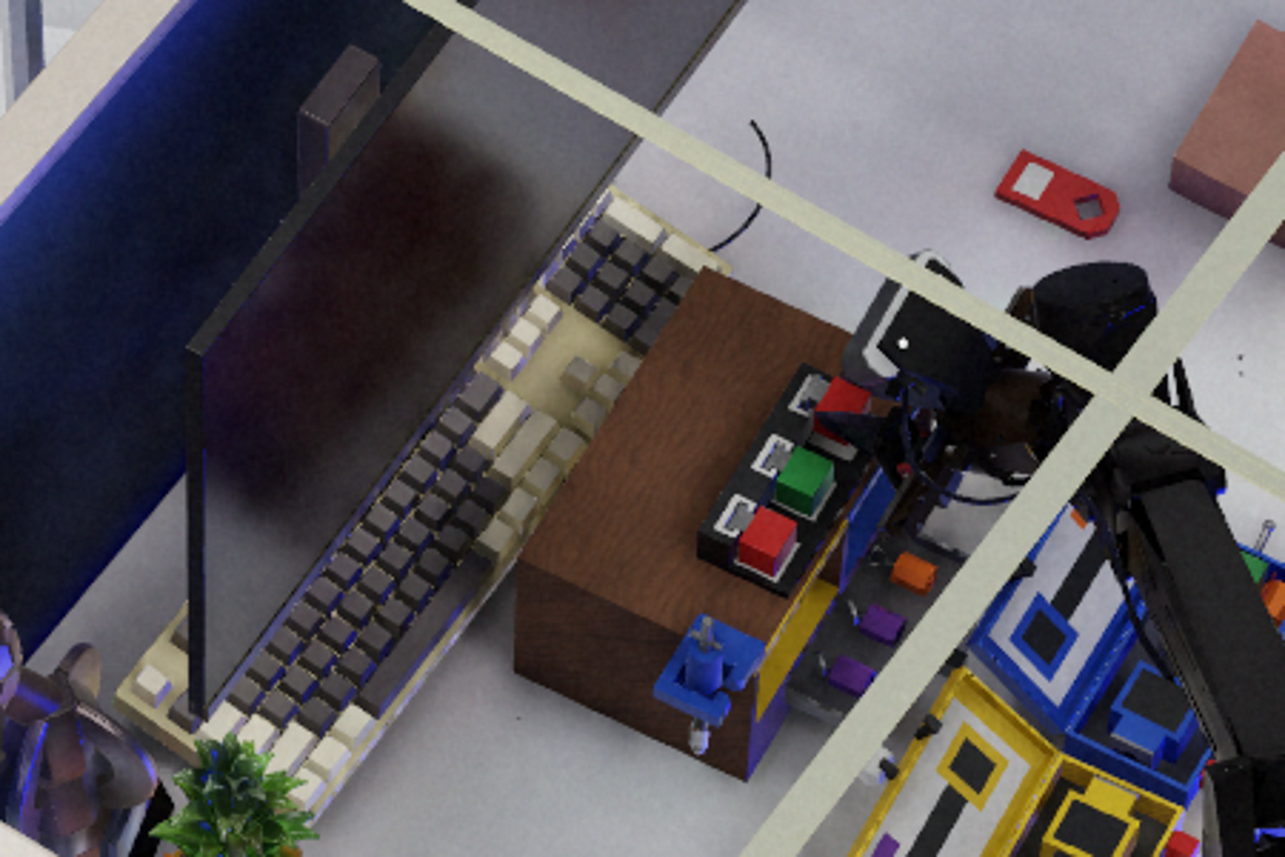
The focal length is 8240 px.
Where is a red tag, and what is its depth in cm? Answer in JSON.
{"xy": [1040, 198], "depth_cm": 473.9}
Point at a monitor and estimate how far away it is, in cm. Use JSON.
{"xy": [438, 238], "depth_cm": 432.3}
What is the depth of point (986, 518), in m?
4.63
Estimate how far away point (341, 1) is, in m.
4.49
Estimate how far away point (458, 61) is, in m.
4.21
